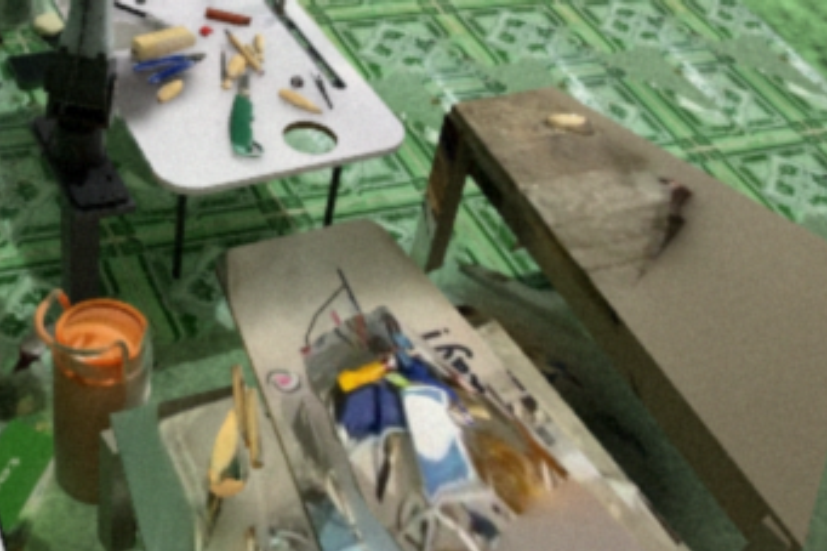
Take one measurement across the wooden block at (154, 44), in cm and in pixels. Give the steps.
True size ≈ 10.1 cm
Edges: (131, 50), (193, 35)
Size in the image = √((193 − 131)² + (50 − 35)²) = 64 px
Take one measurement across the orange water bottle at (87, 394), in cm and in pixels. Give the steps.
True size ≈ 11.4 cm
Edges: (53, 399), (149, 386)
Size in the image = √((149 − 53)² + (399 − 386)²) = 97 px
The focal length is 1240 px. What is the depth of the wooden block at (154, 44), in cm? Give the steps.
Distance = focal length × true size / size in the image = 1240 × 10.1 / 64 = 195.7 cm
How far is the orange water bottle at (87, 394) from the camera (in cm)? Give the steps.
Distance = focal length × true size / size in the image = 1240 × 11.4 / 97 = 145.7 cm
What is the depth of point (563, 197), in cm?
170.4
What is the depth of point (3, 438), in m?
1.629
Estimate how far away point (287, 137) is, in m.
2.205
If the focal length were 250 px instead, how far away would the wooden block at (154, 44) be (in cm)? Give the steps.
Distance = focal length × true size / size in the image = 250 × 10.1 / 64 = 39.5 cm
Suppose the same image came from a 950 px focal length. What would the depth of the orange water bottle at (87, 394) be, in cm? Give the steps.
Distance = focal length × true size / size in the image = 950 × 11.4 / 97 = 111.6 cm
